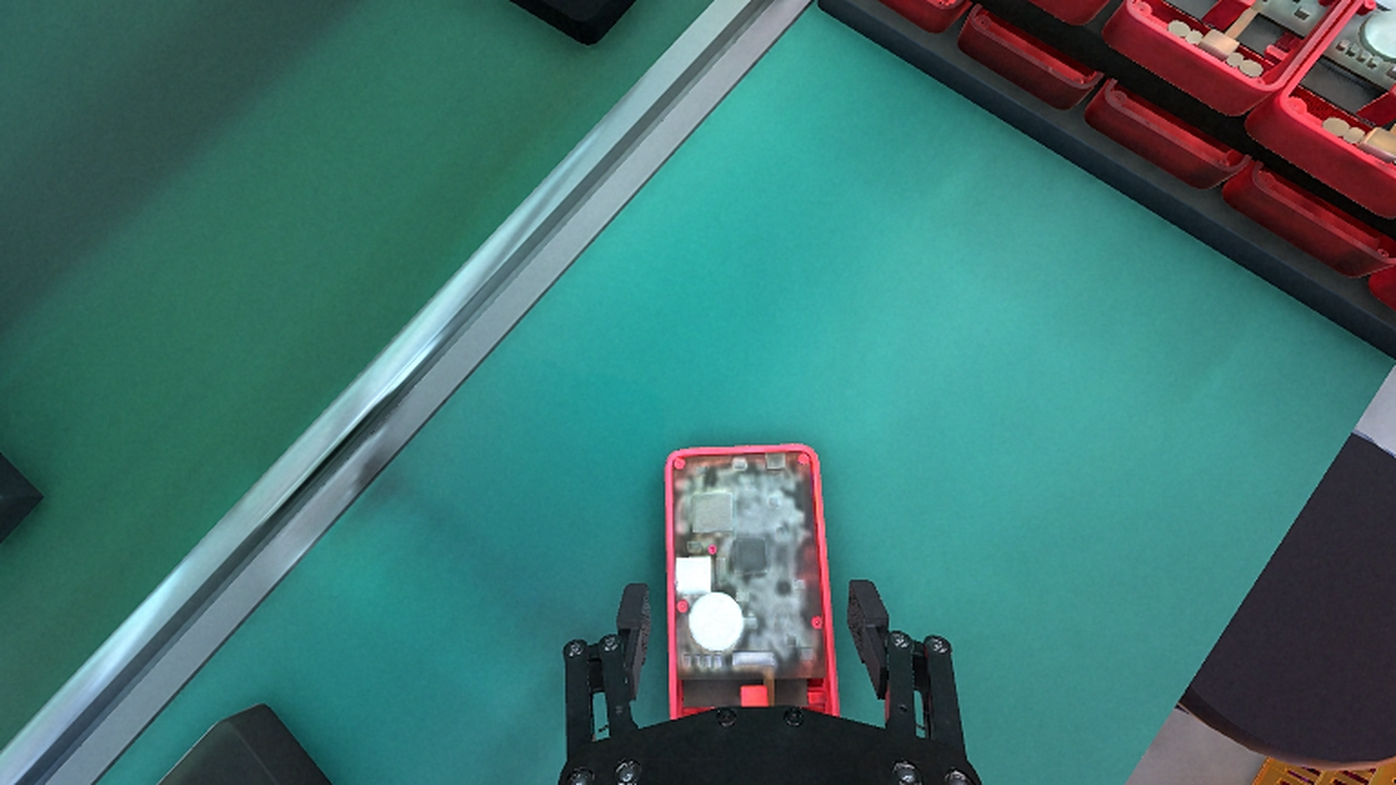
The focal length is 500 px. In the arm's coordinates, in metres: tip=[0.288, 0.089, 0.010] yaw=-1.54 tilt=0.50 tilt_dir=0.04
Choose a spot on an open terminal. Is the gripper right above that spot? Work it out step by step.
Open terminal: pixel (767, 629)
Where the gripper would land: (745, 594)
Error right in the image ≈ 0.009 m
Error up in the image ≈ -0.013 m
Image right, in the arm's axes = (cos(yaw), sin(yaw)) = (cos(-1.54), sin(-1.54)) = (0.031, -1.000)
Image up, in the arm's axes = (-sin(yaw), cos(yaw)) = (1.000, 0.031)
Move = error right · image right + error up · image up = 0.009 · (0.031, -1.000) + (-0.013) · (1.000, 0.031) = (-0.013, -0.009) m
New position = tip + move = (0.288, 0.089) + (-0.013, -0.009) = (0.275, 0.080) m
Distance to move = √((-0.013)² + (-0.009)²) = 0.016 m
Lined up (within 0.02 m)? 0.016 < 0.02, so yes
